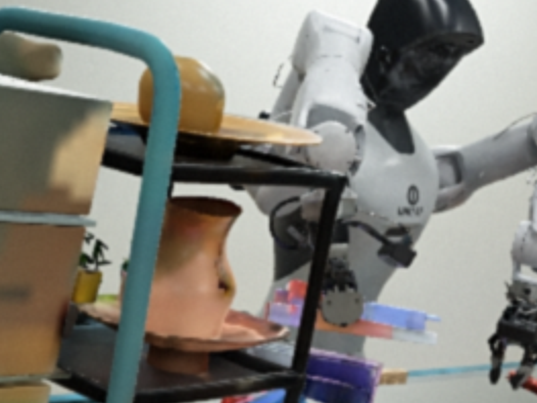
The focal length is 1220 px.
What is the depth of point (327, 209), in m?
1.465
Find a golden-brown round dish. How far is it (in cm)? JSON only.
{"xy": [276, 131], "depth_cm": 149.8}
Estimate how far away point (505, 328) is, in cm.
205.9
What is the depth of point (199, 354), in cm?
148.3
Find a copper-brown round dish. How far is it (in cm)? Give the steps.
Location: (254, 330)
Edges: (147, 358), (281, 325)
Size in the image = √((281 − 147)² + (358 − 325)²) = 138 px
Physical size ≈ 17.2 cm
Depth = focal length × physical size / size in the image = 1220 × 17.2 / 138 = 152.1 cm
